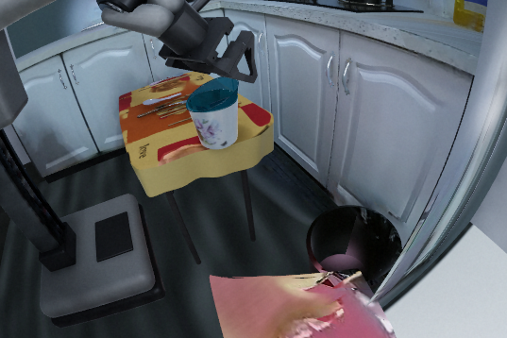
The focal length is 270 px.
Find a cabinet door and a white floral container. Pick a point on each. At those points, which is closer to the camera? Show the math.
Cabinet door: at (49, 113), depth ≈ 122.0 cm
White floral container: at (212, 123), depth ≈ 57.7 cm
Depths: 57.7 < 122.0
Closer to the camera: white floral container
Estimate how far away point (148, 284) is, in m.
0.77
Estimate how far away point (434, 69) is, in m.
0.47
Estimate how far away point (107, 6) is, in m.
0.24
